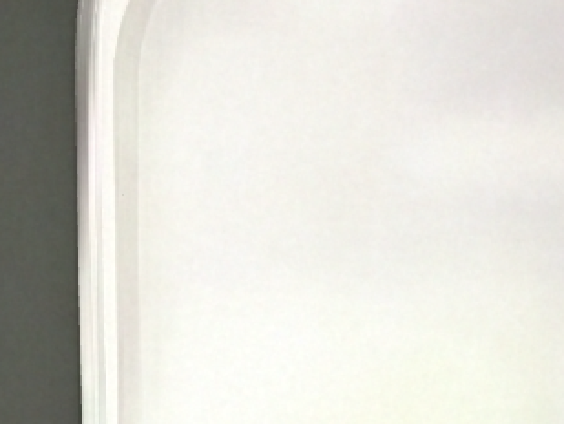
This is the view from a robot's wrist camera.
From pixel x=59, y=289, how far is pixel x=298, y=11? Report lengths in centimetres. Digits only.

7.1

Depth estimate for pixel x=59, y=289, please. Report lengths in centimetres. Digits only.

20.0

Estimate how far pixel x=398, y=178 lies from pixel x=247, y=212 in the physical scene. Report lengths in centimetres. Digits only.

3.2

